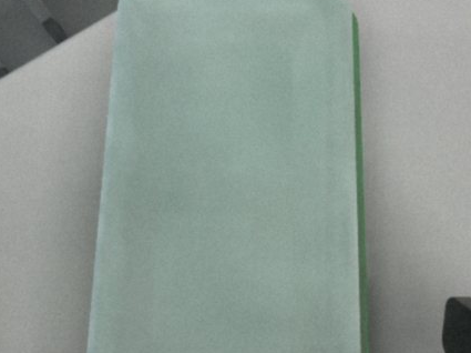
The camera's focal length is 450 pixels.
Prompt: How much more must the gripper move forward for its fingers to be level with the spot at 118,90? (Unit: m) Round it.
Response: 0.04 m

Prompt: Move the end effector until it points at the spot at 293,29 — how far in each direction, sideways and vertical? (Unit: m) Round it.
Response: 0.02 m to the right and 0.06 m up

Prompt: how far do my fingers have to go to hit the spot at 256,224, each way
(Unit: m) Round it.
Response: 0.01 m to the right, 0.01 m up and 0.02 m forward

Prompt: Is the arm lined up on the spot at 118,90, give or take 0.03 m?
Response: no

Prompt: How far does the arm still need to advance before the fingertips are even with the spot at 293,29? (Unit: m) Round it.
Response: 0.04 m

